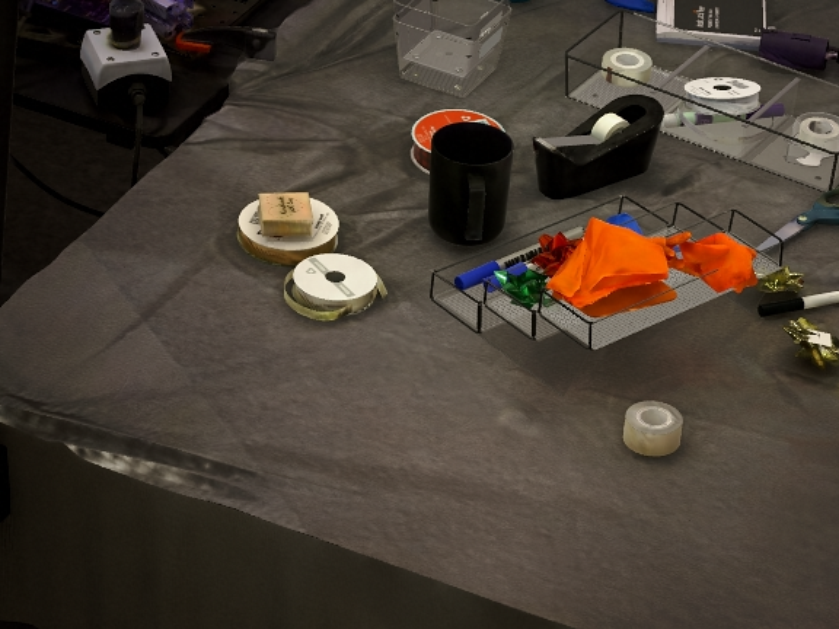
Q: Is the breadth of the clear tape roll @ column 654, row 433 smaller than 0.07 m? Yes or no?
A: Yes
Q: Sanity check: how long is the black mug @ column 477, row 150 really? Reply in plain English.
A: Looks like 0.13 m.
Q: Confirm or deny: the black mug @ column 477, row 150 is wider than 0.12 m. Yes or no?
A: No
